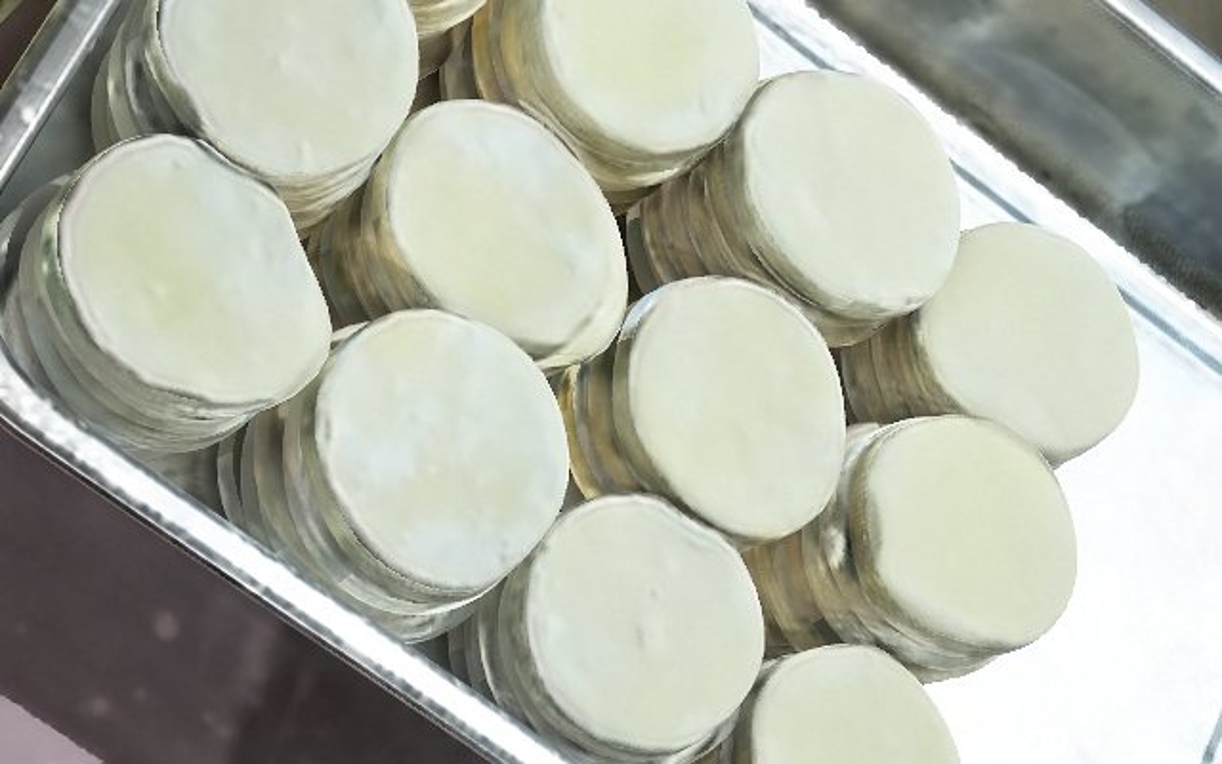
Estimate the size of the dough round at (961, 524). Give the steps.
True size ≈ 6.8 cm
Endpoints: (948, 414), (978, 654)
Size in pixels = √((978 − 948)² + (654 − 414)²) = 242 px
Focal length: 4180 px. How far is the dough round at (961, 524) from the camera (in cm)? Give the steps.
Distance = focal length × true size / size in pixels = 4180 × 6.8 / 242 = 117.5 cm
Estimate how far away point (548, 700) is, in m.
1.08
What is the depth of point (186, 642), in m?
1.10
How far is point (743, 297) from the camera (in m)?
1.14
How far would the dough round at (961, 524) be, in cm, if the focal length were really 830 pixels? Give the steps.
Distance = focal length × true size / size in pixels = 830 × 6.8 / 242 = 23.3 cm
